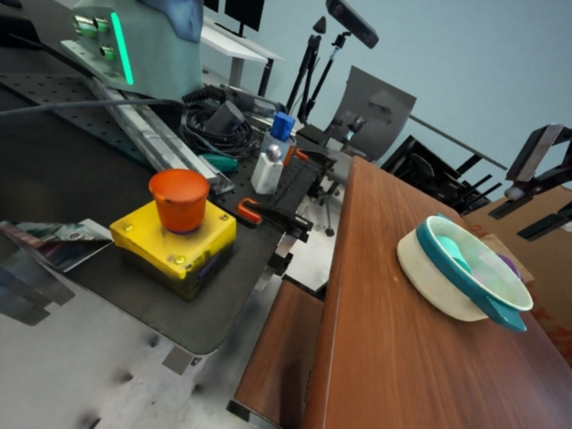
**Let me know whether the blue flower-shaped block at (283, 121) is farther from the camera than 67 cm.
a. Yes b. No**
b

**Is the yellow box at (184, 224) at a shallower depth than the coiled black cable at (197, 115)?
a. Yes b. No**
a

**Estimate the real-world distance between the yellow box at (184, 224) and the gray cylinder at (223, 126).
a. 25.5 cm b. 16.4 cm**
a

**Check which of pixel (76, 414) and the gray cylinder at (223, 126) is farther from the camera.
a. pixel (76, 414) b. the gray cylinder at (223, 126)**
a

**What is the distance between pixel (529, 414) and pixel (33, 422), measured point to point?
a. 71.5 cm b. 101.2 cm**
b

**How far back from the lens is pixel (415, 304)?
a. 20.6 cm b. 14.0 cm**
a

